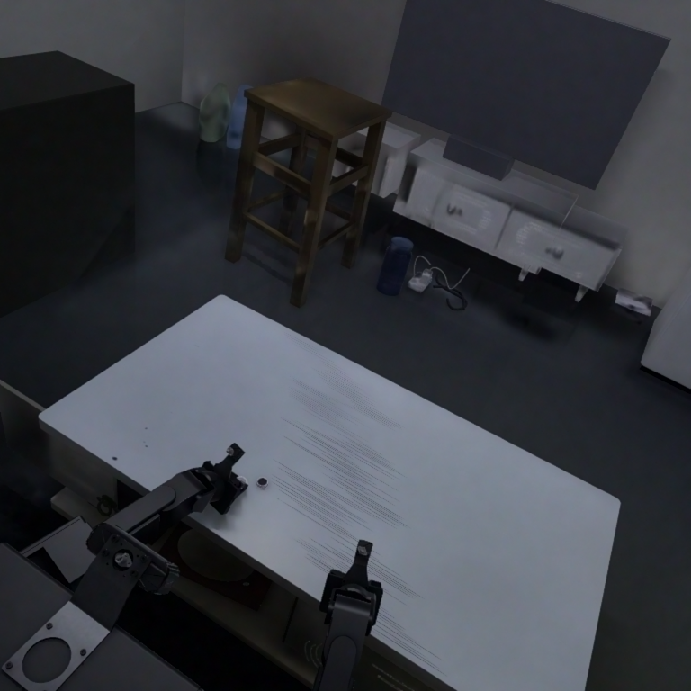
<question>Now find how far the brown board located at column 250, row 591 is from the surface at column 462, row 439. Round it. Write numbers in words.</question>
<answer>Sixty-seven centimetres.</answer>
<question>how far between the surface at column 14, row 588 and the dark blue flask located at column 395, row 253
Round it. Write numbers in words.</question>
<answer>Two hundred thirty-seven centimetres.</answer>
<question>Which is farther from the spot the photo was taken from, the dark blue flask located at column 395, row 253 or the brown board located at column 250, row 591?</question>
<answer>The dark blue flask.</answer>
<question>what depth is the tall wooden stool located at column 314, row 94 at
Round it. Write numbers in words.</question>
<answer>Two hundred fifty-two centimetres.</answer>
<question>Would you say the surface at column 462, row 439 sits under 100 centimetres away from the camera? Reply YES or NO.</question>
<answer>NO.</answer>
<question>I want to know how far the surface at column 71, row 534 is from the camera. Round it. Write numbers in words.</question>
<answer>One hundred centimetres.</answer>
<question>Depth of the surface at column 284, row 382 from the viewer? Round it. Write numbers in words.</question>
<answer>One hundred sixty-three centimetres.</answer>
